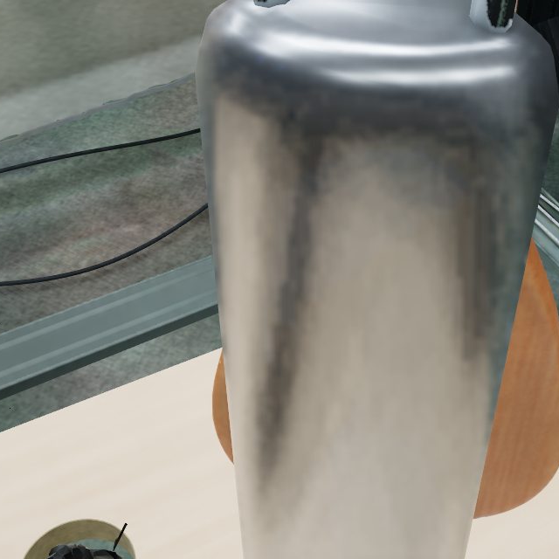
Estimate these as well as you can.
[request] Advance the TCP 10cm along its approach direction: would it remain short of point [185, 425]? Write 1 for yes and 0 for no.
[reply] 1
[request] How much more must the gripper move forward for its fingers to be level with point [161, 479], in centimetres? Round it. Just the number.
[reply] 32
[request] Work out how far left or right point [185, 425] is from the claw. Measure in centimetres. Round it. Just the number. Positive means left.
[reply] 12
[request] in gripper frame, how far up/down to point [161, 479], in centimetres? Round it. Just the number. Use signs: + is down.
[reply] 22
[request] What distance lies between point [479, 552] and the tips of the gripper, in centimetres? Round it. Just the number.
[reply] 39
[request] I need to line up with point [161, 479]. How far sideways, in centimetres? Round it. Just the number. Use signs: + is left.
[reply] 12
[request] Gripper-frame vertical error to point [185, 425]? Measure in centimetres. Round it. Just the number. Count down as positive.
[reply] 21
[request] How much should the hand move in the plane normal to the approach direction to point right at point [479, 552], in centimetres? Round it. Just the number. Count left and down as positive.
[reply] [-2, 25]
